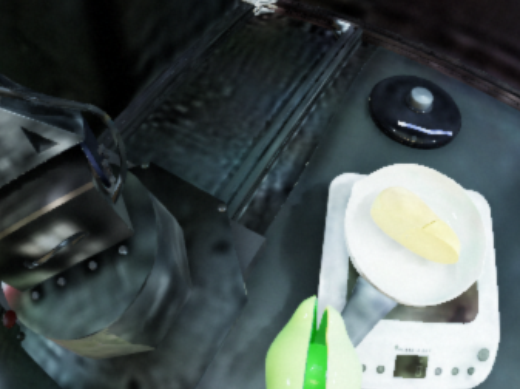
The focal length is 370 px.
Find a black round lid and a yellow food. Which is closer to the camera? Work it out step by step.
Black round lid: pixel (418, 122), depth ~ 38.7 cm
Yellow food: pixel (394, 210), depth ~ 26.6 cm
Compare the depths: 26.6 < 38.7
Closer: yellow food
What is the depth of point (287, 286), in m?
0.31
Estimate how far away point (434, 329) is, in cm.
26.7
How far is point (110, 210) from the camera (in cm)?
17.5
